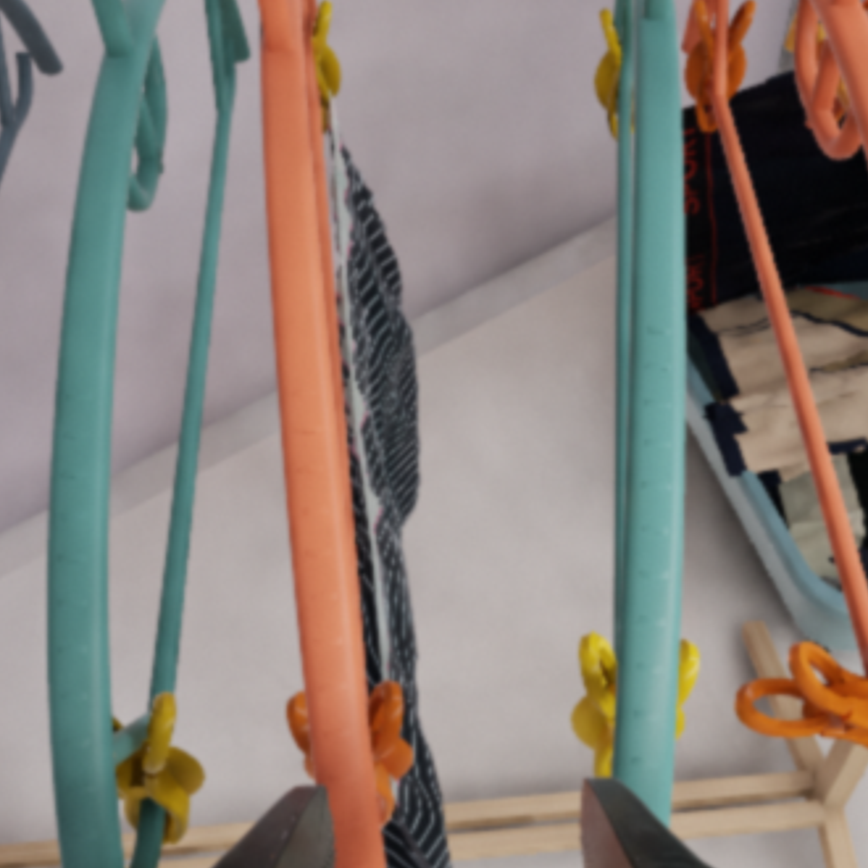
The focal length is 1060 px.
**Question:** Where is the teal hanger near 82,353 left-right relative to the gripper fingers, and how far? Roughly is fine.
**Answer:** left by 7cm

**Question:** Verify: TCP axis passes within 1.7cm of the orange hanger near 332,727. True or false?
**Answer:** false

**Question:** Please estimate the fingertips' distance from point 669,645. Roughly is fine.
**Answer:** about 5cm

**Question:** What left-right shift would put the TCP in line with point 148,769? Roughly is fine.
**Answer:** left by 6cm

